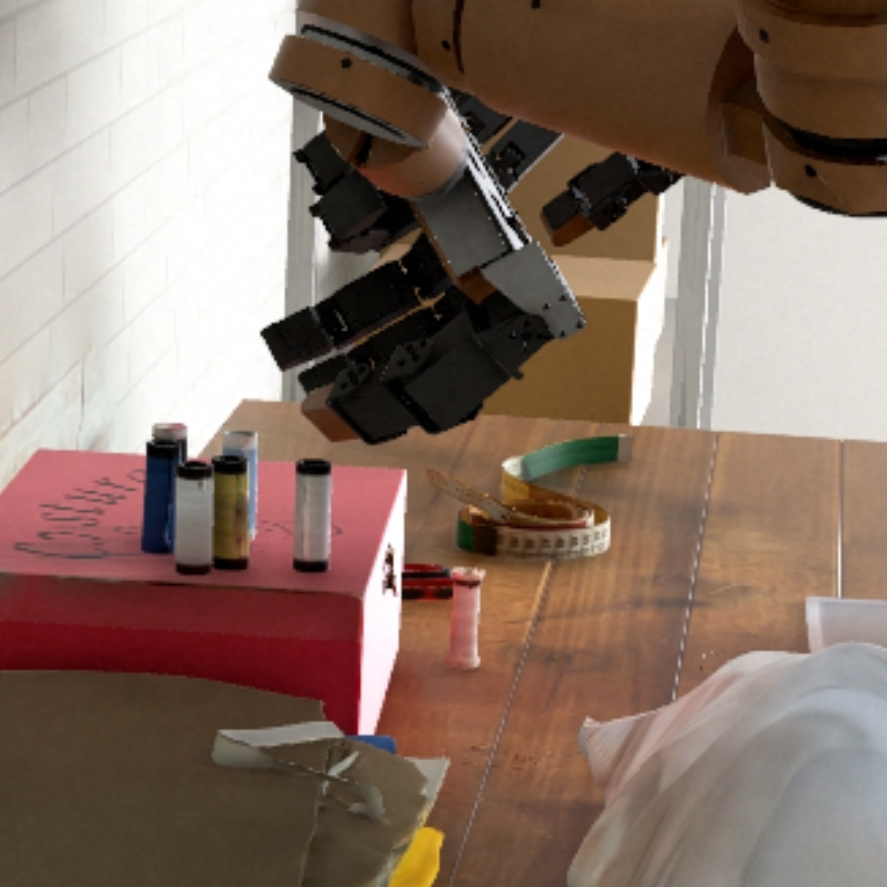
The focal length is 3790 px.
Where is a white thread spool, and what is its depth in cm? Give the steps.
Position in the image: (316, 505)
Endpoints: (311, 459), (311, 572)
Size in pixels = 572 - 459 = 113 px
Actual size ~ 5.8 cm
Depth = focal length * actual size / size in pixels = 3790 * 5.8 / 113 = 194.5 cm
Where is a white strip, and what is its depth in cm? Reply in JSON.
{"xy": [234, 747], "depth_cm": 174.9}
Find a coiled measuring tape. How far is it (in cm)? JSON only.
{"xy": [516, 522], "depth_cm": 243.9}
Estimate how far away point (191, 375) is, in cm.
327.4
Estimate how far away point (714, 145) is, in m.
1.49
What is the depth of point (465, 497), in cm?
246.6
